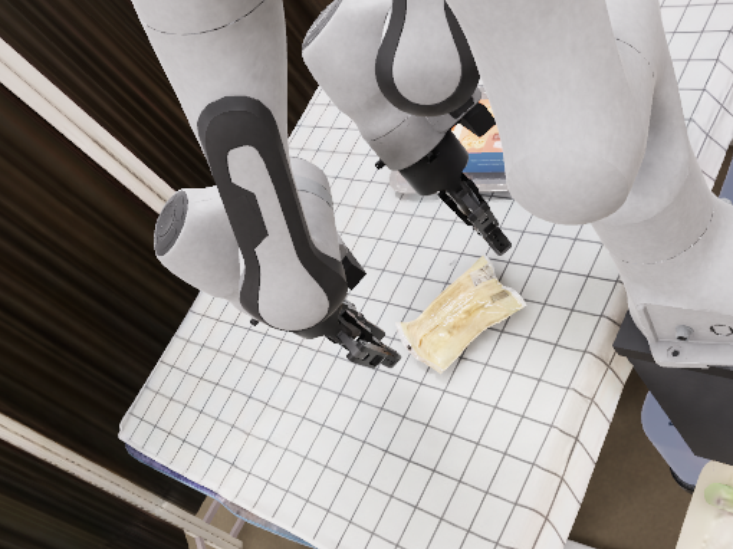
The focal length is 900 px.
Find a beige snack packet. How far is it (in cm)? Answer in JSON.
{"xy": [441, 322], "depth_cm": 111.1}
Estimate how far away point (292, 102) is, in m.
2.286
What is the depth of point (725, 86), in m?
1.137
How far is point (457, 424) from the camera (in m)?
1.069
